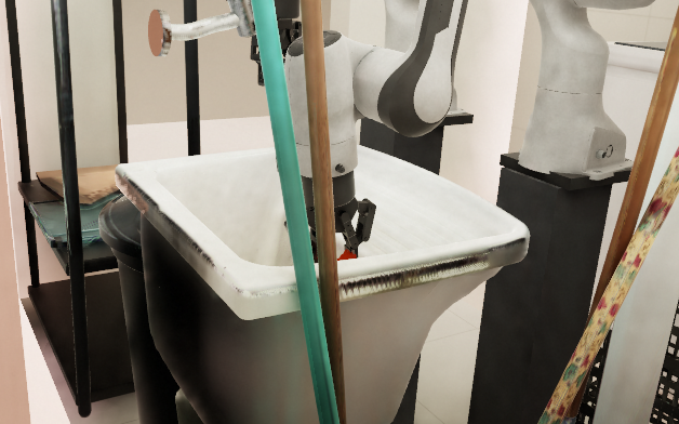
So how far away from us is the black rack at <94, 356> in this picture?
It's roughly 6.8 feet from the lens.

In terms of distance from the camera, does the floral broom handle at <581, 361> exceed the spot at pixel <542, 87>? Return a boolean.
false

What's the range from the camera to the teal pole at <292, 209>?
Depth: 2.6 feet.

Which object lies further away from the lens, the wall tap at <159, 23> or the spot at pixel <74, 162>?
The more distant is the spot at pixel <74, 162>.

Give the 3D distance separating the floral broom handle at <581, 361> and the teal pole at <292, 209>.
Roughly 1.3 feet in a straight line.

For this image, determine the depth of the spot at pixel <3, 300>.
4.8 feet.

